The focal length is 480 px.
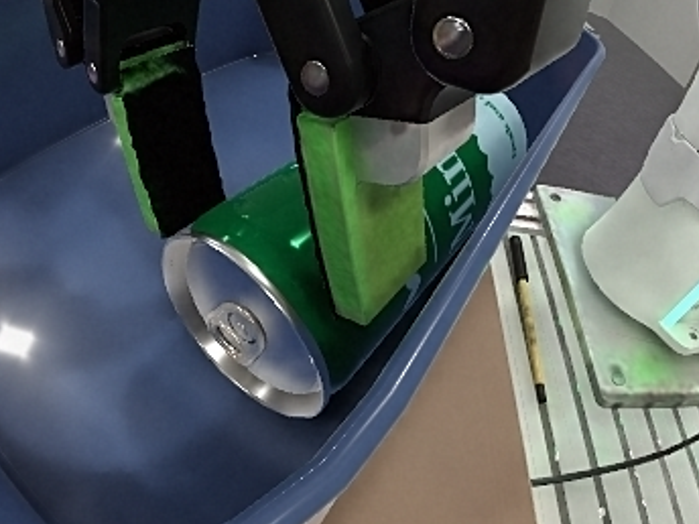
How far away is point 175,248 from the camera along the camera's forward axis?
11.0cm

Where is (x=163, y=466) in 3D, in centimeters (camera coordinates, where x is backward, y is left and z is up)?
(-10.9, 4.9, -5.1)

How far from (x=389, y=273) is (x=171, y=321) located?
0.271 feet

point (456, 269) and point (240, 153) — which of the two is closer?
point (456, 269)

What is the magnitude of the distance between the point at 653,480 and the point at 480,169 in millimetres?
268

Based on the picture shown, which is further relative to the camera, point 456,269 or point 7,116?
point 7,116

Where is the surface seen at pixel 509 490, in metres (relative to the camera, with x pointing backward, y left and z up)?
(-0.124, -0.043, -0.068)

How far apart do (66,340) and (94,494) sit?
4.8cm

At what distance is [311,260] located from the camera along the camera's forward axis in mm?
95

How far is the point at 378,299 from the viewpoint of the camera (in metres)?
0.086

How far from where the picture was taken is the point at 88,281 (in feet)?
0.470

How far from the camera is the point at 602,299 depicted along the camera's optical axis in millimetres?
359

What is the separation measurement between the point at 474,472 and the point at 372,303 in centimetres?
7.6

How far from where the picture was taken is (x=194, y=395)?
124 mm

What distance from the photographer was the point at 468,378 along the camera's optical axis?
0.151 metres

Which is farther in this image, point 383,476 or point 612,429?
point 612,429

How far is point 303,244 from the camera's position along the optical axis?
0.096 meters

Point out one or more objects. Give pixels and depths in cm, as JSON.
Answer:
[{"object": "thin rod", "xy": [521, 267], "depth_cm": 37.5}]
